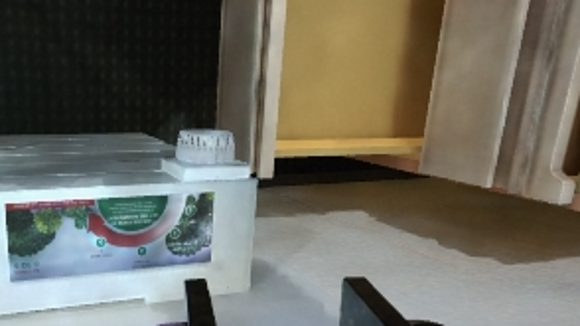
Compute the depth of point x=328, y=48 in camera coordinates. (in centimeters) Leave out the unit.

79.7

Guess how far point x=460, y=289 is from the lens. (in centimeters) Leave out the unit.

62.9

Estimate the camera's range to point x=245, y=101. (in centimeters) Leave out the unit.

67.2

